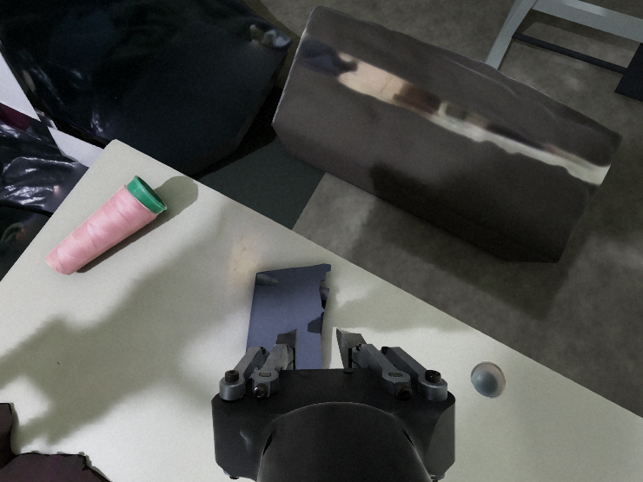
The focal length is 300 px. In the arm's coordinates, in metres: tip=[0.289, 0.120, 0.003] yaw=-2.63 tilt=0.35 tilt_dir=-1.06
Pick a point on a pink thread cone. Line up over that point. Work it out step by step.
Pink thread cone: pixel (78, 247)
Where the gripper would land: (316, 332)
Offset right in the picture ≈ -0.202 m
Offset up in the picture ≈ 0.073 m
Picture right, in the arm's axes = (cos(yaw), sin(yaw)) = (cos(-2.63), sin(-2.63)) = (-0.872, -0.490)
Picture up, in the arm's axes = (-sin(yaw), cos(yaw)) = (0.490, -0.872)
Move = offset right × picture right + offset up × picture up = -0.202 × (-0.872, -0.490) + 0.073 × (0.490, -0.872) = (0.212, 0.035) m
Goal = tip + move = (0.289, 0.120) + (0.212, 0.035) = (0.501, 0.155) m
Length of the move = √(0.212² + 0.035²) = 0.215 m
Lined up to begin with (within 0.02 m)? 0.215 ≥ 0.02, so no
